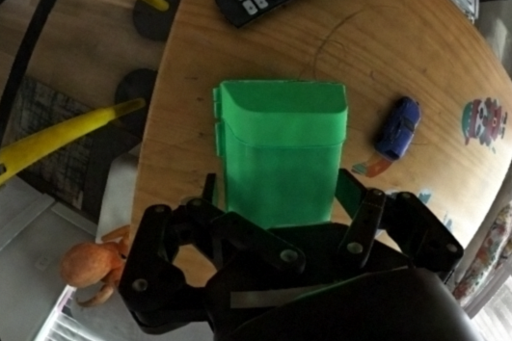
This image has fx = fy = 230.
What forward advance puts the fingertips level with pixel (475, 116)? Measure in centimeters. 4.4 cm
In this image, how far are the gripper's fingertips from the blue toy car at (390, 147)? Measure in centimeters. 12.4 cm
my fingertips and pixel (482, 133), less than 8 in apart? no
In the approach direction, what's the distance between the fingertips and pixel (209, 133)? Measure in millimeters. 47 mm
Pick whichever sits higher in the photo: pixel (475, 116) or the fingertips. pixel (475, 116)
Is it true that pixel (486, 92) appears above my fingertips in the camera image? yes
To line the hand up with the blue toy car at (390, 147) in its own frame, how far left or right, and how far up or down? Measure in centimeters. 12.0 cm to the right and 1.7 cm up
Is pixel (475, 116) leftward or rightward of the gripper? right
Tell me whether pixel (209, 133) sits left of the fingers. yes
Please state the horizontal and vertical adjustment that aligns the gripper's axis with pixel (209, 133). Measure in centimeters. 5.4 cm to the left and 2.0 cm up
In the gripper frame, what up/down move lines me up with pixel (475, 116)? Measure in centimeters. 6.3 cm up
